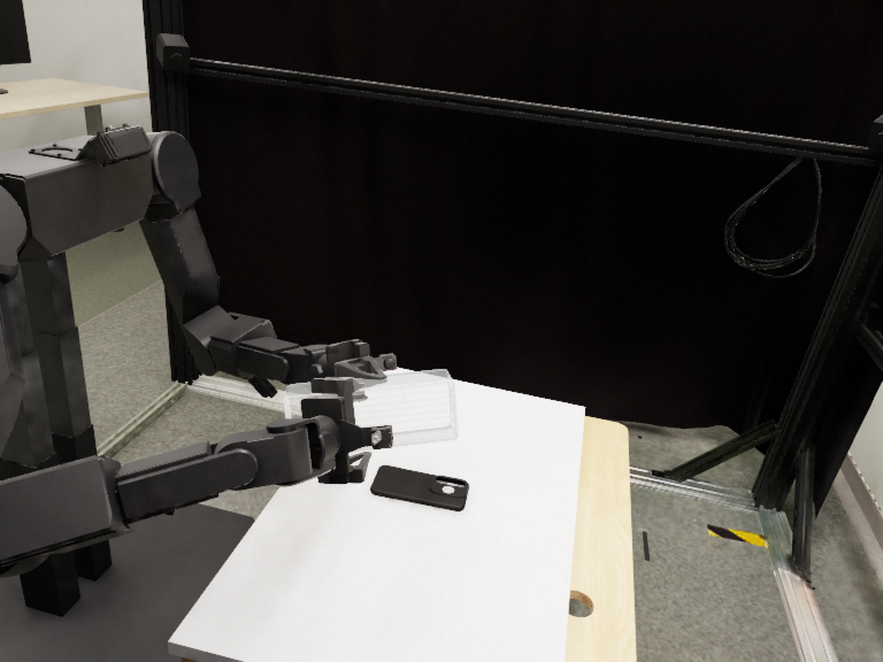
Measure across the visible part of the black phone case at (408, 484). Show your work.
Real size ≈ 16.4 cm
Edge pixels: (373, 478), (466, 496)
Size in pixels = sqrt((466 - 373)^2 + (496 - 478)^2) = 95 px
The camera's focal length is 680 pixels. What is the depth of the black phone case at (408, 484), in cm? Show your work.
Distance from the camera = focal length * real size / size in pixels = 680 * 16.4 / 95 = 117.4 cm
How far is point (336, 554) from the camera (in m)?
1.03
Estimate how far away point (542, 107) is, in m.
1.87
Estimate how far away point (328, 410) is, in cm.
90.5
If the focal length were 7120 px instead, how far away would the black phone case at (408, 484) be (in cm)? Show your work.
Distance from the camera = focal length * real size / size in pixels = 7120 * 16.4 / 95 = 1229.1 cm
